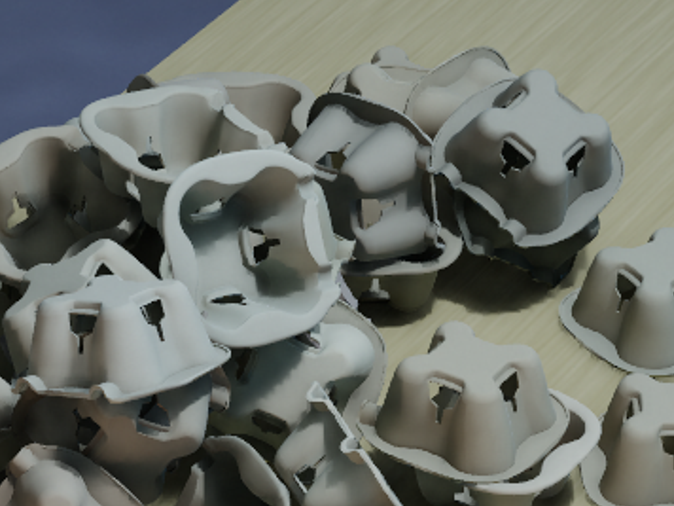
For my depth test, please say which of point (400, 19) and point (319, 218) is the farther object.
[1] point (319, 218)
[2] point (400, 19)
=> [2] point (400, 19)
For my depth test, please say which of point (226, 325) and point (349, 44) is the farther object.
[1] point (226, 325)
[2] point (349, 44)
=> [2] point (349, 44)
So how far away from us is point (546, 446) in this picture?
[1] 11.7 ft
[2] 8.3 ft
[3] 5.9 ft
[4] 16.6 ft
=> [2] 8.3 ft
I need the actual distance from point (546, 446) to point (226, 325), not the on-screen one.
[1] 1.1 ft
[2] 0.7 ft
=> [2] 0.7 ft
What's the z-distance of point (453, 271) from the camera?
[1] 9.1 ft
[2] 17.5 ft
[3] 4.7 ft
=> [1] 9.1 ft
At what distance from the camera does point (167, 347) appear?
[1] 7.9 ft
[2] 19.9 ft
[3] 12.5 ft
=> [1] 7.9 ft
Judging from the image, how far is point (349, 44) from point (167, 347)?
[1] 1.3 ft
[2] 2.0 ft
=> [2] 2.0 ft
